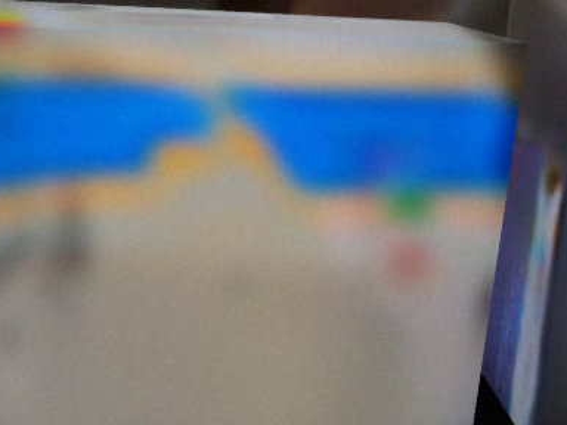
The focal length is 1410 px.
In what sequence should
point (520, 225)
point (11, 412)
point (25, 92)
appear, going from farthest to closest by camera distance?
point (520, 225), point (11, 412), point (25, 92)

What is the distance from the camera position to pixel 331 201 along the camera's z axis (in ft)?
1.02

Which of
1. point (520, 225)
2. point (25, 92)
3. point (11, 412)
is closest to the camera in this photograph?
point (25, 92)

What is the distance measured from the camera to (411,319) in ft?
1.07

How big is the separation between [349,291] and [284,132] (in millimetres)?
42

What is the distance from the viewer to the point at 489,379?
0.39m

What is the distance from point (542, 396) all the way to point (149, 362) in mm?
98

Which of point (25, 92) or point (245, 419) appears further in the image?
point (245, 419)

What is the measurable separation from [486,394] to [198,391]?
93mm

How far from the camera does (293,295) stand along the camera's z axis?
1.051 feet

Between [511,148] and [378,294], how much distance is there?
0.147 feet

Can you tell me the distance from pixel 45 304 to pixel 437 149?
9.4 centimetres

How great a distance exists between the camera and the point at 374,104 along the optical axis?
0.30 meters

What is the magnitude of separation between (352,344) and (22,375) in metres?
0.08

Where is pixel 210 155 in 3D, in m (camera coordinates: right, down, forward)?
(-0.016, -0.012, 0.306)

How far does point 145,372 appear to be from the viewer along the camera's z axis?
324 millimetres

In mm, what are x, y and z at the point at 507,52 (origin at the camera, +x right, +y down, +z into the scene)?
(48, -34, 303)

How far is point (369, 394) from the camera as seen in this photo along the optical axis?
332 mm

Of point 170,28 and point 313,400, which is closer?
point 170,28

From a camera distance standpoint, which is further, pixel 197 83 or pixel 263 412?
pixel 263 412

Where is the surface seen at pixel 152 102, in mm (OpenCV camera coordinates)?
(-28, -23, 300)

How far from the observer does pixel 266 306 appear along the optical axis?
321 mm

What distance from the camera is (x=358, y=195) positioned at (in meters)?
0.31
